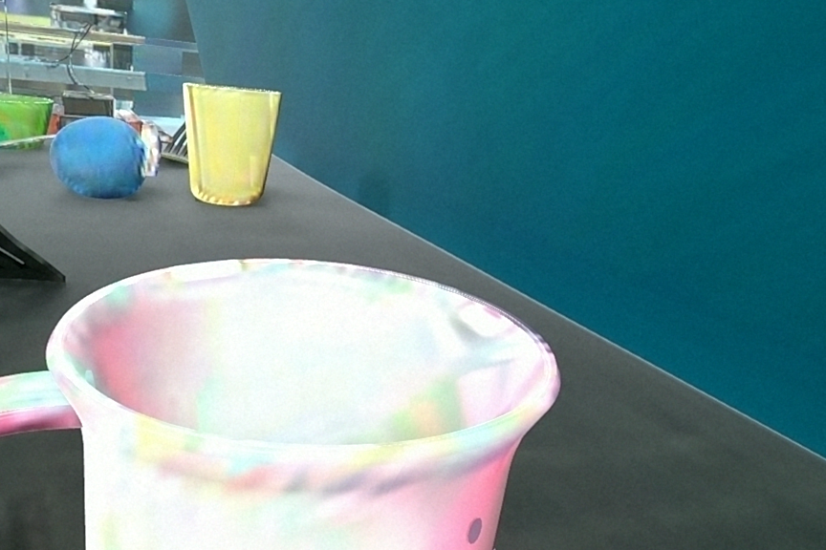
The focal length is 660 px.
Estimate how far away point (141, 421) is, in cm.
6.9
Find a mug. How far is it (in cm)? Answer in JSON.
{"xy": [240, 442], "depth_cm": 6.6}
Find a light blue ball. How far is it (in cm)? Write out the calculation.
Location: (85, 162)
Opposite edges: (102, 198), (115, 118)
Apparent span = sqrt((115 - 102)^2 + (198 - 118)^2) = 81 px
Physical span: about 6.1 cm
Distance = focal length * physical span / apparent span = 660 * 6.1 / 81 = 49.7 cm
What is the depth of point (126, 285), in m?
0.111
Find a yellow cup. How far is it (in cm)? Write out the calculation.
Location: (227, 126)
Opposite edges: (222, 204), (233, 86)
Apparent span = sqrt((233 - 222)^2 + (204 - 86)^2) = 119 px
Physical span: about 9.0 cm
Distance = focal length * physical span / apparent span = 660 * 9.0 / 119 = 49.9 cm
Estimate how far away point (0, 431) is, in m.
0.078
